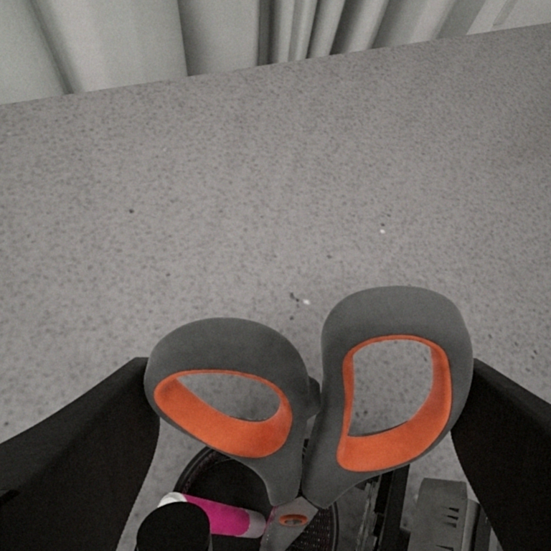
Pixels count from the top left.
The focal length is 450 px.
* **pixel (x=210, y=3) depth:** 20.1 inches
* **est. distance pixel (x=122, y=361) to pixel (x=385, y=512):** 8.9 inches
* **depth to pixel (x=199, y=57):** 22.6 inches
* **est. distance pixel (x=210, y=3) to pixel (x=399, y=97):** 10.2 inches
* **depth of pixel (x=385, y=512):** 10.0 inches
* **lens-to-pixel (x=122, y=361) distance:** 14.2 inches
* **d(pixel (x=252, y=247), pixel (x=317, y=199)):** 3.8 inches
